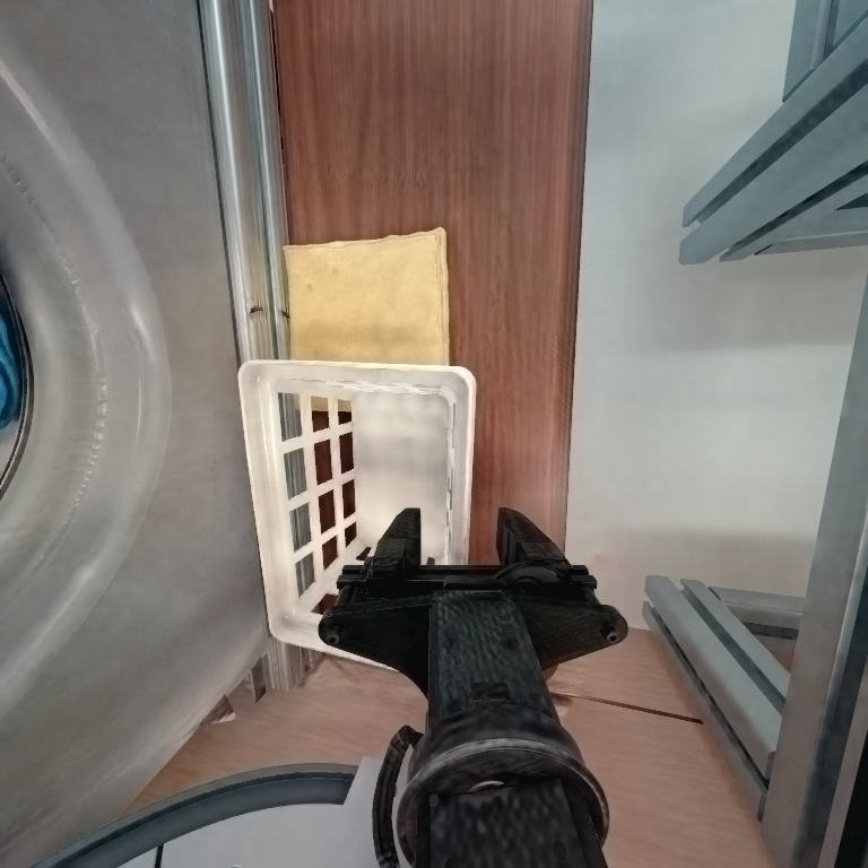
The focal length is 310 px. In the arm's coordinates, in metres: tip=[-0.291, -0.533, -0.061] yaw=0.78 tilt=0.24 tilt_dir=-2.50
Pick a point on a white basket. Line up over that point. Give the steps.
White basket: at (433, 460)
Going straight down, the gripper lands at: (467, 506)
Error right in the image ≈ -0.021 m
Error up in the image ≈ 0.030 m
Image right, in the arm's axes = (cos(yaw), sin(yaw)) = (cos(0.78), sin(0.78)) = (0.711, 0.703)
Image up, in the arm's axes = (-sin(yaw), cos(yaw)) = (-0.703, 0.711)
Move = error right * image right + error up * image up = -0.021 * (0.711, 0.703) + 0.030 * (-0.703, 0.711) = (-0.036, 0.007) m
New position = tip + move = (-0.291, -0.533) + (-0.036, 0.007) = (-0.327, -0.526) m
Length of the move = sqrt((-0.036)^2 + 0.007^2) = 0.037 m
Lined up before the move (within 0.02 m)? 0.037 >= 0.02, so no
